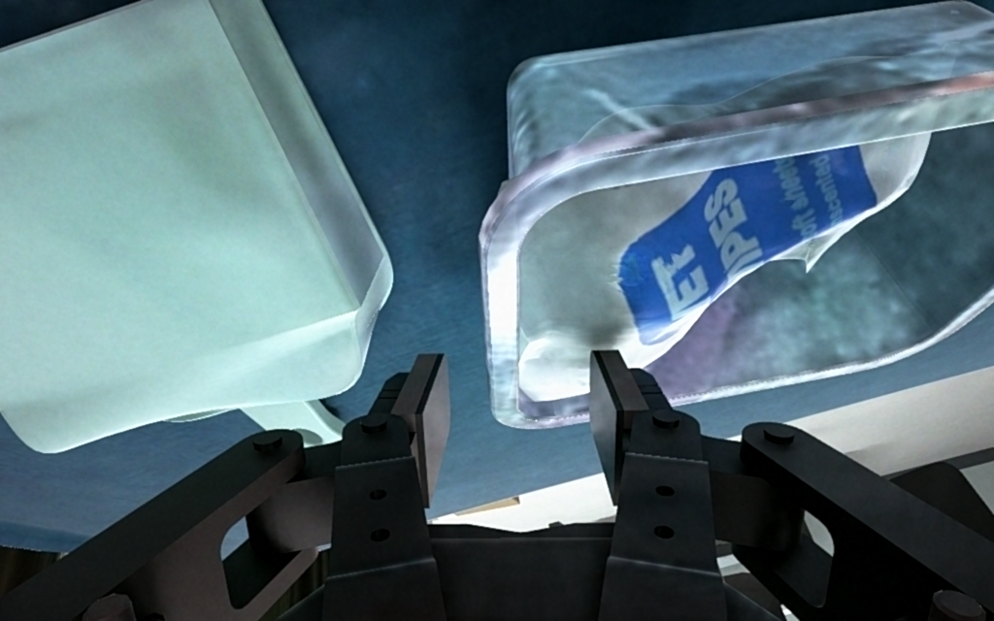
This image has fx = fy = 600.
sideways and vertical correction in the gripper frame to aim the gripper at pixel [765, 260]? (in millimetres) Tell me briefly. Move 62 millimetres right and 33 millimetres up.
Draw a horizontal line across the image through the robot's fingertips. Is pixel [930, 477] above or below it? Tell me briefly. In the image, pixel [930, 477] is below the robot's fingertips.
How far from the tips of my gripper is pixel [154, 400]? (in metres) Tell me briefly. The separation between the fingertips and pixel [154, 400] measures 0.116 metres.
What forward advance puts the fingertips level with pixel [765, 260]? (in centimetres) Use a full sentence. The axial distance from the jaws to pixel [765, 260] is 1.2 centimetres.
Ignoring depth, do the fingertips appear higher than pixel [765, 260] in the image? No.
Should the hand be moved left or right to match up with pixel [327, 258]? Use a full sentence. Compared with the jaws, pixel [327, 258] is off to the left.
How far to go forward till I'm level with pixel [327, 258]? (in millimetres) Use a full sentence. To be level with pixel [327, 258], the gripper must still advance 8 millimetres.
